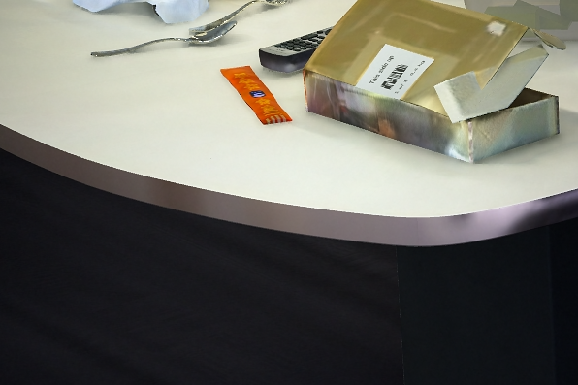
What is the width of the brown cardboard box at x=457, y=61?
0.5 feet
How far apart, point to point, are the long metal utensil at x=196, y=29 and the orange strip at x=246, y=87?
0.8 feet
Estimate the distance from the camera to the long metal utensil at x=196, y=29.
11.2 feet
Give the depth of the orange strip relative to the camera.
10.4 feet
